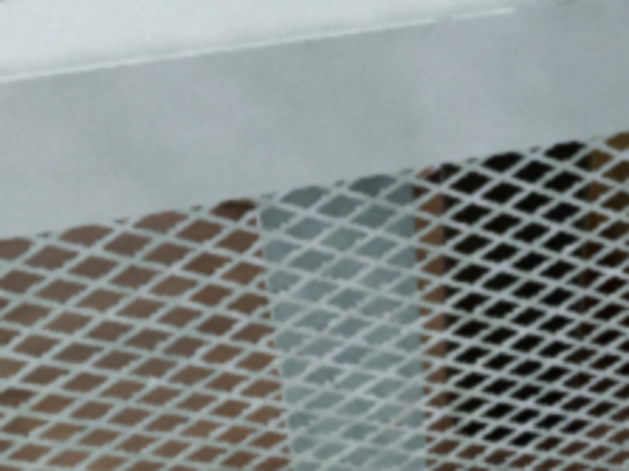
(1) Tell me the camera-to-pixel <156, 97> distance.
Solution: 7.7 cm
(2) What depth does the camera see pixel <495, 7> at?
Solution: 7.9 cm
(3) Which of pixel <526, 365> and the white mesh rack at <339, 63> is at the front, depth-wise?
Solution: The white mesh rack at <339, 63>
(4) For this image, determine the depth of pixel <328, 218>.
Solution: 8.5 cm
